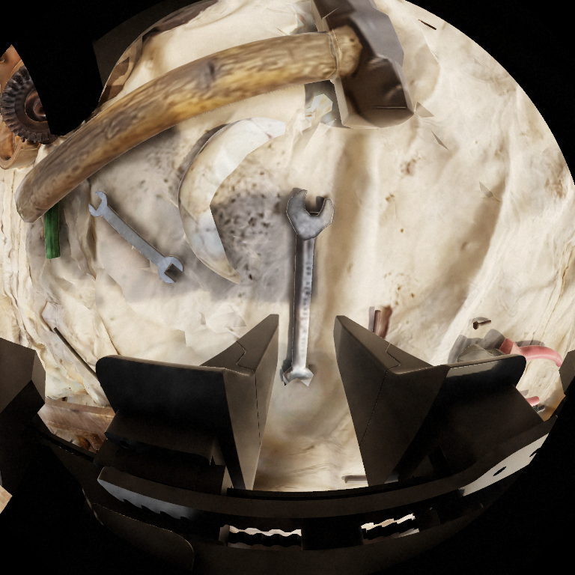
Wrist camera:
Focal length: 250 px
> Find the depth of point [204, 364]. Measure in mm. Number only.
62
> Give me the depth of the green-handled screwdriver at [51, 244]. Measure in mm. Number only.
140
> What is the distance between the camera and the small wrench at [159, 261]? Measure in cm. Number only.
13.9
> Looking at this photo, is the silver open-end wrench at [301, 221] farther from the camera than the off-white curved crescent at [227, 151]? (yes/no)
yes
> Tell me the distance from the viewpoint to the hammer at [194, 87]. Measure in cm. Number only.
9.4
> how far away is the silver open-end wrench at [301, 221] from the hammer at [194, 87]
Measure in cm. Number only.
9.5
